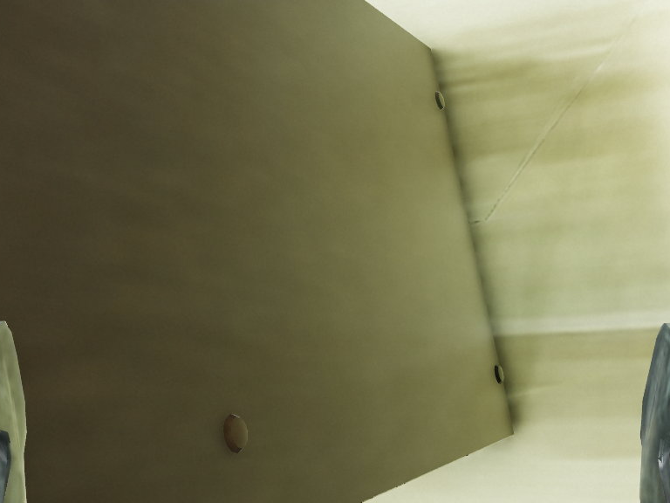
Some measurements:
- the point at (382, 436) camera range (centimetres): 32.2
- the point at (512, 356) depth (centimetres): 46.7
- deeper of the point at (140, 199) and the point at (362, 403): point at (362, 403)
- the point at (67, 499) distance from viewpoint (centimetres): 18.2
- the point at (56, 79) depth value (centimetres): 20.9
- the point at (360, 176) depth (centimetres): 36.1
